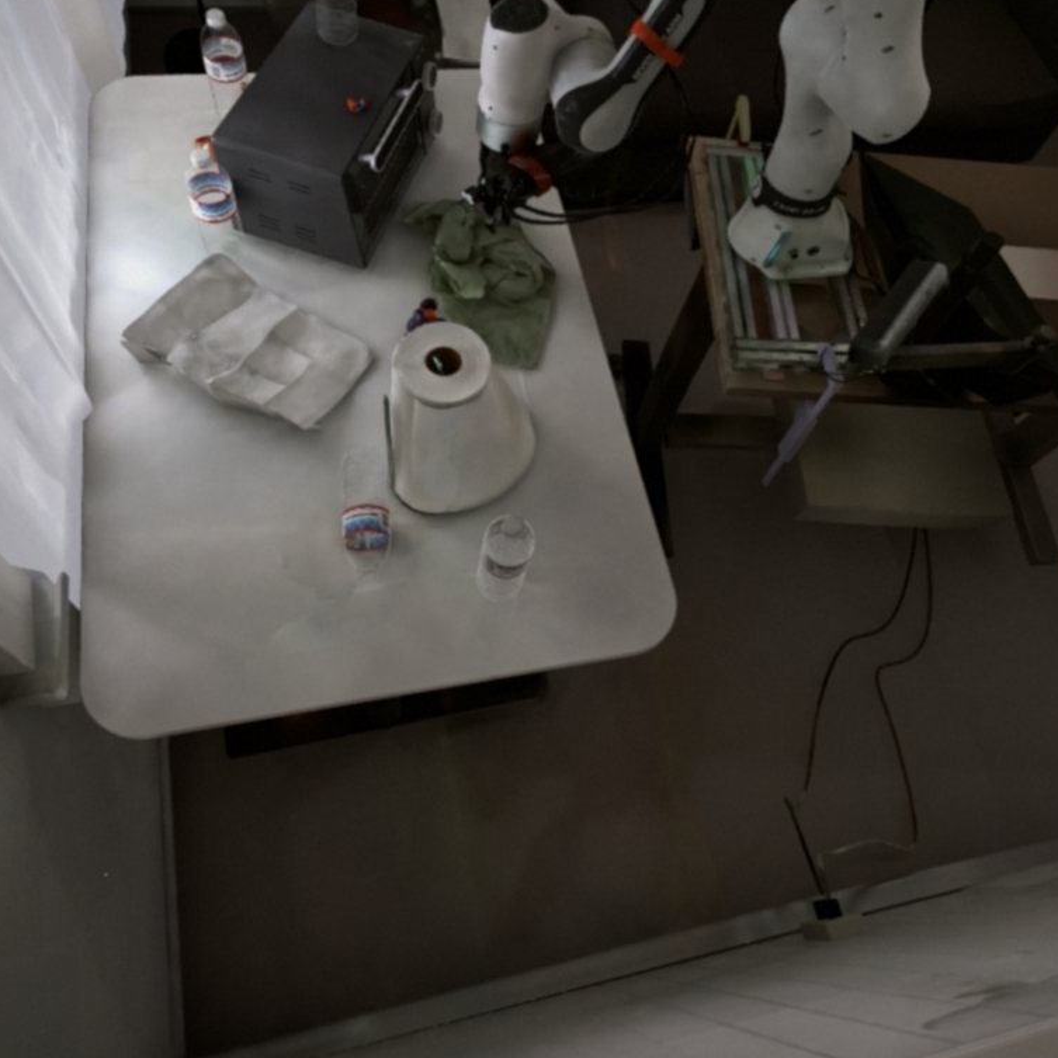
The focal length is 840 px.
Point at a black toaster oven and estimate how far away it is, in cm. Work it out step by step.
Pixel: (347, 207)
Edge pixels: (268, 239), (385, 25)
Size in pixels = √((385 − 268)² + (239 − 25)²) = 244 px
Actual size ≈ 39.8 cm
Depth = focal length × actual size ÷ size in pixels = 840 × 39.8 ÷ 244 = 137.0 cm
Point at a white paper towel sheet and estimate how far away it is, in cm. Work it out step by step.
Pixel: (330, 357)
Edge pixels: (161, 296), (334, 405)
Size in pixels = √((334 − 161)² + (405 − 296)²) = 204 px
Actual size ≈ 29.5 cm
Depth = focal length × actual size ÷ size in pixels = 840 × 29.5 ÷ 204 = 121.5 cm
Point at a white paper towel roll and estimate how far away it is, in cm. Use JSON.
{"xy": [467, 434], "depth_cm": 103.8}
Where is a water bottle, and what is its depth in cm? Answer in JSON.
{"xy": [219, 196], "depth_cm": 123.8}
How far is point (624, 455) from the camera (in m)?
1.301
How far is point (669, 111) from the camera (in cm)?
220.5
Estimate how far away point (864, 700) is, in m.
1.969
